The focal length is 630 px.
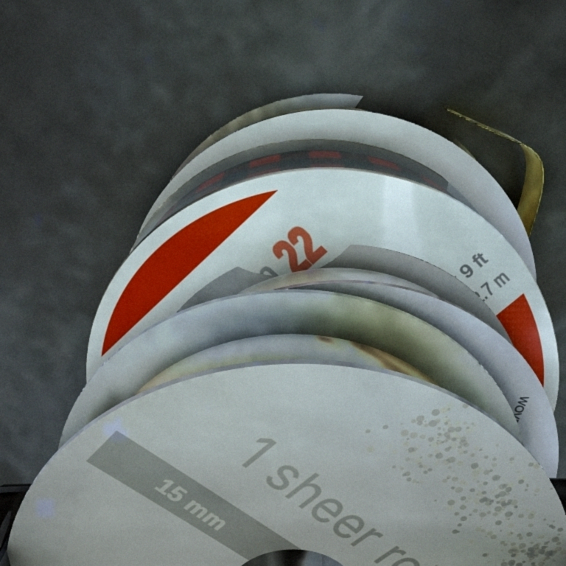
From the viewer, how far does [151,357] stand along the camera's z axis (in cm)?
9.8

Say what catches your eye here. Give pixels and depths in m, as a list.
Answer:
- plaid ribbon spool (312, 212): 0.115 m

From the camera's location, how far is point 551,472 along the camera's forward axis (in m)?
0.117

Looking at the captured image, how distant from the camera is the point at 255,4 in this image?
14.6cm

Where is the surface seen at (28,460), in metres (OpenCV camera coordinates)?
(-0.080, 0.056, 0.197)

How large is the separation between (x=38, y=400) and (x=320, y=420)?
0.452 feet

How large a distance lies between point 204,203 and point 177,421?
48mm

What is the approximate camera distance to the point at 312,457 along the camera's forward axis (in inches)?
3.21

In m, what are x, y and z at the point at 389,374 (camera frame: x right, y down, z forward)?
(0.013, 0.011, 0.076)

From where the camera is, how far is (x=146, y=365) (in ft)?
0.324

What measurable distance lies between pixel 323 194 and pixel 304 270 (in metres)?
0.015

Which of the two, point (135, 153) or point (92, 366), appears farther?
point (135, 153)

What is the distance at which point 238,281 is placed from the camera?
0.398 ft

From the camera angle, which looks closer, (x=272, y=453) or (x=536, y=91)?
(x=272, y=453)

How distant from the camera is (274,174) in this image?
0.112m

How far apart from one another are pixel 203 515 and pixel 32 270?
0.360 feet

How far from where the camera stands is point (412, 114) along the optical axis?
0.147 metres
